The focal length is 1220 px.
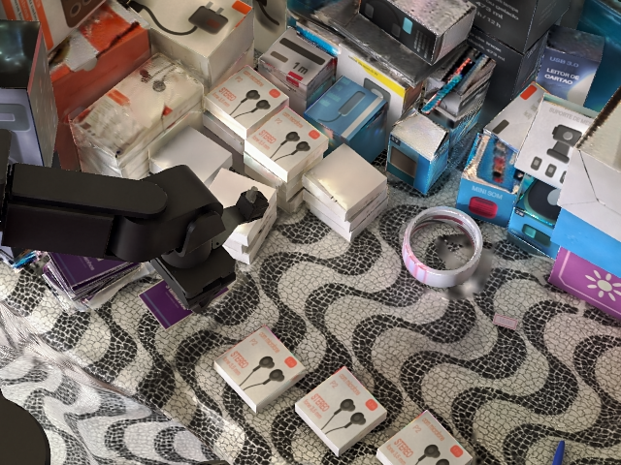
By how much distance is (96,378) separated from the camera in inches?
56.68

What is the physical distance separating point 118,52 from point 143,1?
3.28 inches

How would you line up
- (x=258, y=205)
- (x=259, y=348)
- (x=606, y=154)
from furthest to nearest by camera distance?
(x=259, y=348), (x=258, y=205), (x=606, y=154)

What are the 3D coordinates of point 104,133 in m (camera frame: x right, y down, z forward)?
(-0.246, -0.118, 1.453)

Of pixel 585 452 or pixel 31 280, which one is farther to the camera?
pixel 31 280

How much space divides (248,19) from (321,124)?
0.159 m

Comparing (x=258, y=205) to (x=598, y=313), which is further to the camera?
(x=598, y=313)

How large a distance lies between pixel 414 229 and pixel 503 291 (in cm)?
13.4

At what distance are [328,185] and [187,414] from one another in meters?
0.323

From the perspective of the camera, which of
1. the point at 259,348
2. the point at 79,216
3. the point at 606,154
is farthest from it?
the point at 259,348

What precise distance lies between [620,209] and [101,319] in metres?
0.618

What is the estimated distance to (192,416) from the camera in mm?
1409

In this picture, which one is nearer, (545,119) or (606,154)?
(606,154)

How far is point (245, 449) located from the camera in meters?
1.387

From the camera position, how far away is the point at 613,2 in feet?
4.879

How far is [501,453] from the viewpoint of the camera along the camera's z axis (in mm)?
1389

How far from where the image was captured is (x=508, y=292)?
59.27 inches

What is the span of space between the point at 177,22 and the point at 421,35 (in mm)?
300

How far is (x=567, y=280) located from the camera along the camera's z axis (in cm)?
148.4

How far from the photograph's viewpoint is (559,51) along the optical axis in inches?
58.89

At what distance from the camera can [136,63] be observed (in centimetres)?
151.0

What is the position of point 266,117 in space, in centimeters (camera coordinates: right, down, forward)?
(-5.5, -14.2, 151.1)

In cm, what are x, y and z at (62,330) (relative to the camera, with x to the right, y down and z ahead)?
(-29.7, 11.8, 146.0)
